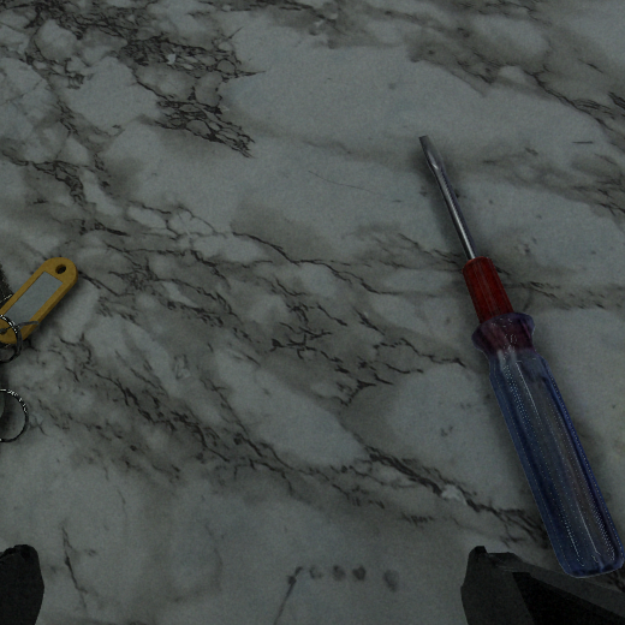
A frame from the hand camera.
(1) How much further from the camera does the surface at column 251, row 349 appear to be than the surface at column 385, row 501? Tell me briefly.
Solution: My estimate is 3.5 cm.
(2) Depth comparison between the surface at column 256, row 517 and the surface at column 287, row 165: which is farther? Tell me briefly.
Solution: That's the surface at column 287, row 165.
(3) Which is farther away in this picture, the surface at column 75, row 338 or the surface at column 248, row 102? Tell me briefly.
Solution: The surface at column 248, row 102, by depth.
(4) If I'm looking through this camera, how far away is the surface at column 221, row 109? Tell me briefly.
Solution: Depth: 33.2 cm.
(5) Between the surface at column 385, row 501 and the surface at column 248, row 102, how far is it? Tell me briefly.
Solution: It comes to 21.7 cm.
